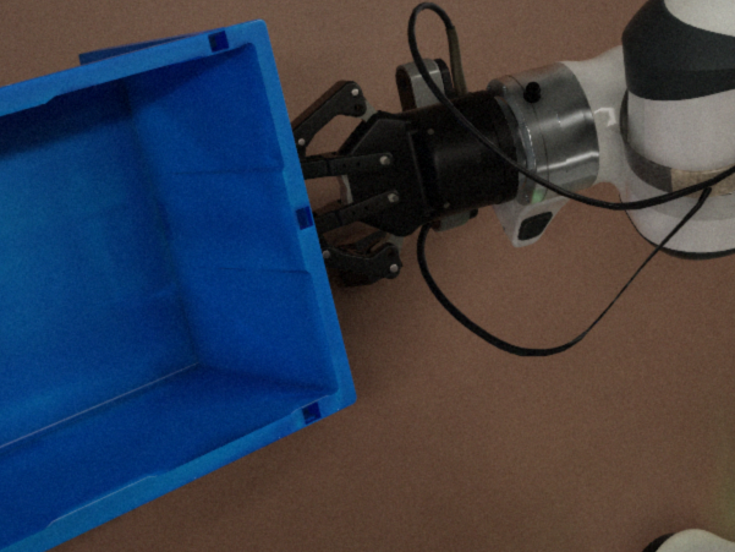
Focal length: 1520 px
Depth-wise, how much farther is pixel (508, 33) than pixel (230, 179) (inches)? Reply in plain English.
My estimate is 14.9 inches.
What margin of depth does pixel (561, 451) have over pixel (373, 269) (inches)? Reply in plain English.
13.1 inches, approximately.
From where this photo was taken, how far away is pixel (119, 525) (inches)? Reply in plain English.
That's 42.4 inches.
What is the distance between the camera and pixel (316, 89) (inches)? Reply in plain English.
About 47.5 inches.
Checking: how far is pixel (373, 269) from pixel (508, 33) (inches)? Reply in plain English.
They're about 16.1 inches apart.
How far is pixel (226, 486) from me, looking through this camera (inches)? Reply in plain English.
44.6 inches, roughly.
